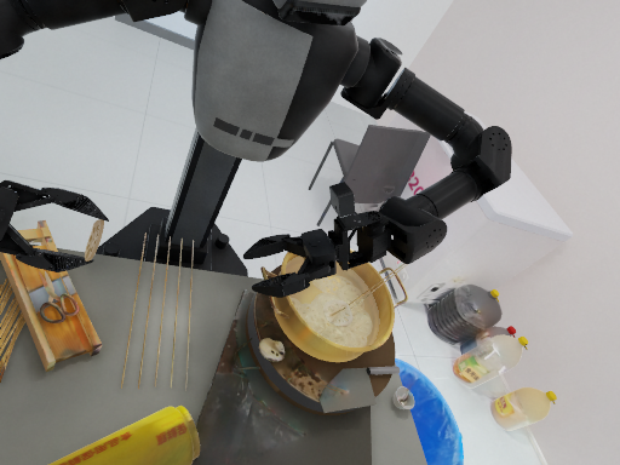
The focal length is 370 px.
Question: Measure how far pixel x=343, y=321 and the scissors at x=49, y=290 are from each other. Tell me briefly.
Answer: Pixel x=343, y=321 and the scissors at x=49, y=290 are 62.1 centimetres apart.

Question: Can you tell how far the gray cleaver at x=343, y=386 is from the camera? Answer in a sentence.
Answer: Seen from the camera, the gray cleaver at x=343, y=386 lies at a depth of 82.8 centimetres.

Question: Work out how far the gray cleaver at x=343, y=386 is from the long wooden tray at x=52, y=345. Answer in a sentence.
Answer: The direct distance between the gray cleaver at x=343, y=386 and the long wooden tray at x=52, y=345 works out to 58.1 centimetres.

